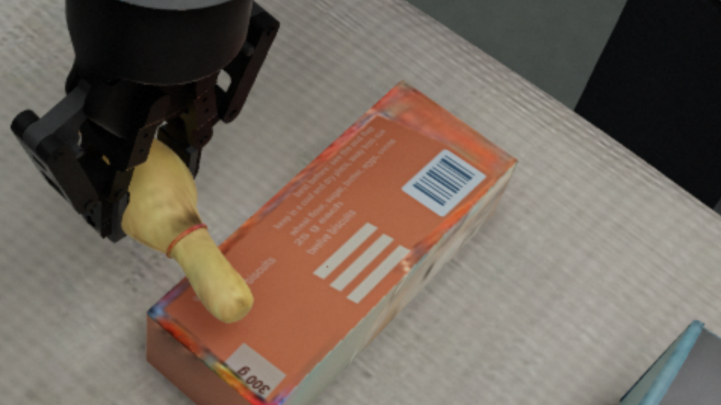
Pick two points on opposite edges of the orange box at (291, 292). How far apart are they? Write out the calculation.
Physical span ≈ 22.6 cm
Edge pixels: (190, 398), (459, 119)
Apparent span = √((459 - 190)² + (398 - 119)²) = 388 px
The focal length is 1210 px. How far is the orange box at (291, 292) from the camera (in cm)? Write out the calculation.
Distance = focal length × physical span / apparent span = 1210 × 22.6 / 388 = 70.5 cm
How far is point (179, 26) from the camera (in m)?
0.449
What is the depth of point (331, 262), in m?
0.642
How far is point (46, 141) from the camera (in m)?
0.486
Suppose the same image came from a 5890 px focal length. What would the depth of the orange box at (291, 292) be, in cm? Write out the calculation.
Distance = focal length × physical span / apparent span = 5890 × 22.6 / 388 = 343.1 cm
